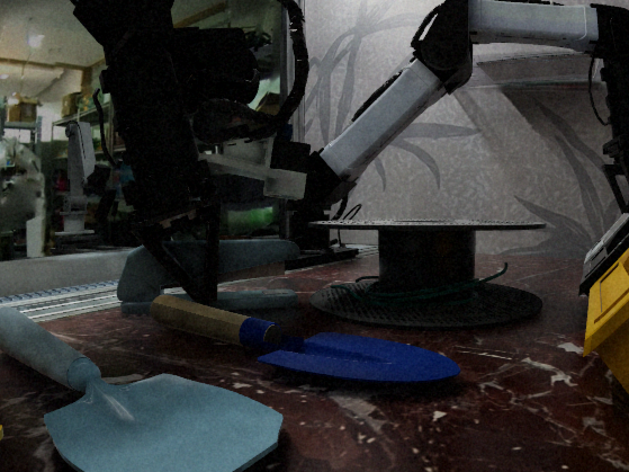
[INFO] the light blue shovel at (113, 424) depth: 0.136 m
[INFO] the blue trowel at (316, 353) z-depth: 0.223 m
[INFO] depth of the spot at (138, 163): 0.315 m
[INFO] real distance the light blue shovel at (113, 424) to the blue trowel at (316, 353): 0.114 m
